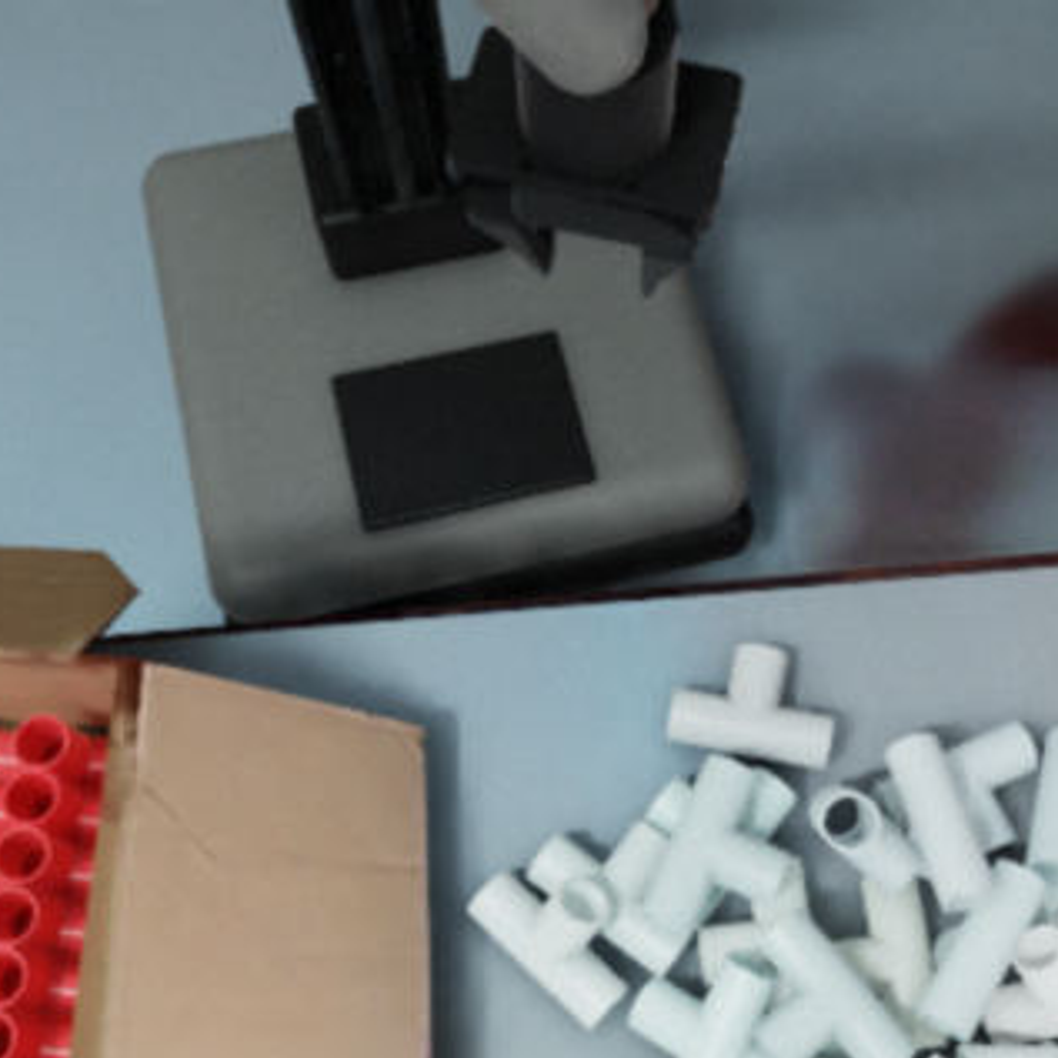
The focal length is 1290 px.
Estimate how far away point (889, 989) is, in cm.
54.1
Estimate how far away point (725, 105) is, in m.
0.486
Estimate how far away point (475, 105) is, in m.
0.481
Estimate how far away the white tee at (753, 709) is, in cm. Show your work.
Real span ~ 4.9 cm
Edge pixels: (745, 753), (765, 647)
Span in the image = sqrt((765 - 745)**2 + (753 - 647)**2) = 108 px
Depth = focal length * real span / span in the image = 1290 * 4.9 / 108 = 58.5 cm
